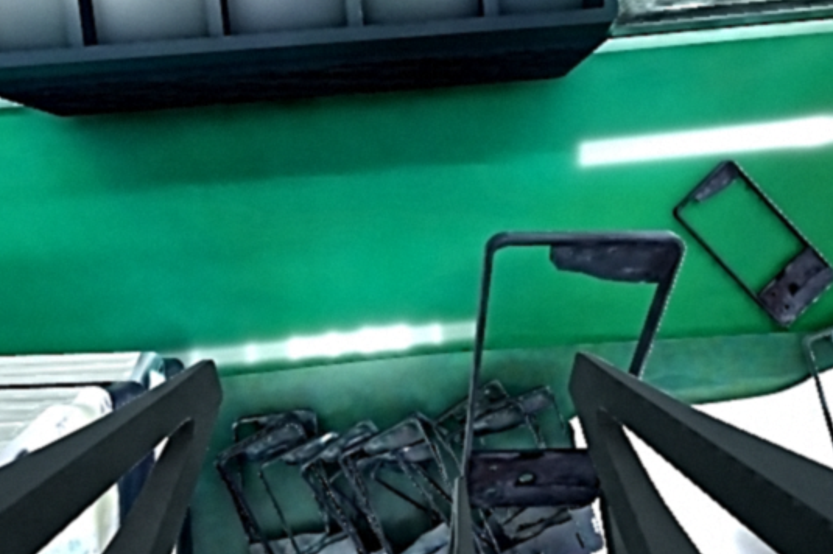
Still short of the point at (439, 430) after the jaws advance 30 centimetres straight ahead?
no
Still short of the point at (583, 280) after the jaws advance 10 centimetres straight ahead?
yes
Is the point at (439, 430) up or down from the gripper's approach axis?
The gripper should go down.
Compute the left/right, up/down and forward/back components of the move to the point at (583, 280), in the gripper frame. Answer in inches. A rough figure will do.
Move 8 inches right, 5 inches down and 10 inches forward.
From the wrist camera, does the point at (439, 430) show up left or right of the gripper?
right
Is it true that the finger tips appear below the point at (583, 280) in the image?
Yes.
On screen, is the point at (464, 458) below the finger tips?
Yes.
